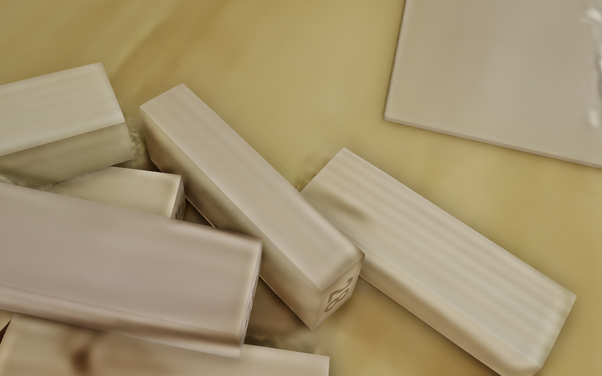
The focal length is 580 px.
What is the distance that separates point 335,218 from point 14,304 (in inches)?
2.78

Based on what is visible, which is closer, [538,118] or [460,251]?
[460,251]

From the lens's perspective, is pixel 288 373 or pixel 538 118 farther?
pixel 538 118

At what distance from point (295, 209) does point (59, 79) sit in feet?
0.211

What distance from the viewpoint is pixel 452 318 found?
0.129 meters

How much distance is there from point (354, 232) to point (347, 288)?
1.3 centimetres

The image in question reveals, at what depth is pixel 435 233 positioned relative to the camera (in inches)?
5.40

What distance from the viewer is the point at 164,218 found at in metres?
0.117

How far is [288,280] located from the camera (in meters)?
0.128

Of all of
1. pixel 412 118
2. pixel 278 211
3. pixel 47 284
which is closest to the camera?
pixel 47 284

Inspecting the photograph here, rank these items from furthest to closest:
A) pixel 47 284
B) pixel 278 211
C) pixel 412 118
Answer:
pixel 412 118 > pixel 278 211 > pixel 47 284

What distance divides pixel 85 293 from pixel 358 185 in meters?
0.068

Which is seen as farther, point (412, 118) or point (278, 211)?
point (412, 118)

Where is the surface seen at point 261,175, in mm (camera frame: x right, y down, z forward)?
(-9, -3, 133)

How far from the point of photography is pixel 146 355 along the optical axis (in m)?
0.115

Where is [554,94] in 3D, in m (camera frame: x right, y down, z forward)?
(0.082, -0.030, 0.187)

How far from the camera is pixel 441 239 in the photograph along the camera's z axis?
136 millimetres

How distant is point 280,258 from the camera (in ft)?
0.409

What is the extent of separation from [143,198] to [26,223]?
29mm

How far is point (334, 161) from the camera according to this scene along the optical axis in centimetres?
14.7

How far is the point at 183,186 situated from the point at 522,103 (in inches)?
4.33

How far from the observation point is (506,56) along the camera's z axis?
0.644 ft

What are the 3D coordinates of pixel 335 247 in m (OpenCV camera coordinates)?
(0.008, 0.013, 0.124)
